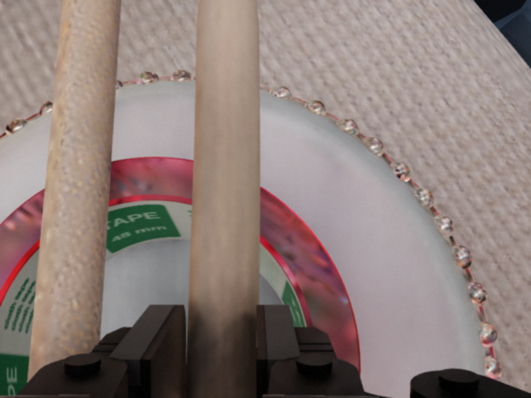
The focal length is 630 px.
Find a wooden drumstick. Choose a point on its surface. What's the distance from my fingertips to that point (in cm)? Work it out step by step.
Where the fingertips would meet: pixel (218, 363), depth ~ 12.4 cm
Wooden drumstick: pixel (75, 220), depth ~ 14.9 cm
Ahead = object depth - fingertip depth = 14.9 - 12.4 = 2.5 cm
Right of the fingertips ~ -3.6 cm
Down from the fingertips ~ -2.7 cm
Total distance = sqrt(ahead**2 + right**2 + down**2) = sqrt(2.5**2 + (-3.6)**2 + (-2.7)**2) = 5.1 cm
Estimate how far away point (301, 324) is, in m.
0.170
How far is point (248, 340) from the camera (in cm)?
12.9
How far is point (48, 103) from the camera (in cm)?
23.8
